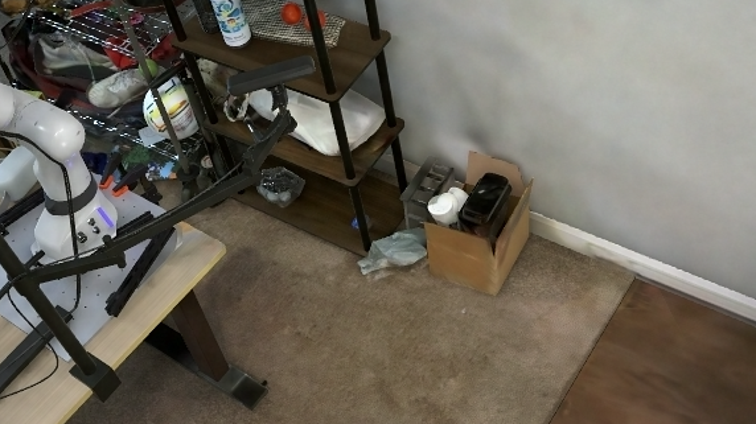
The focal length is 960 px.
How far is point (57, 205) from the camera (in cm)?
222.6
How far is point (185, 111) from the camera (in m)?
3.152
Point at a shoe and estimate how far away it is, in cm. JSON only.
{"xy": [115, 97], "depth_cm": 334.5}
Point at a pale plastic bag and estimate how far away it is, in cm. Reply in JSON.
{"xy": [395, 245], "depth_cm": 302.5}
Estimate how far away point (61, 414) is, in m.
2.062
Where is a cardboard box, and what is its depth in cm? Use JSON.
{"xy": [472, 258], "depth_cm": 284.1}
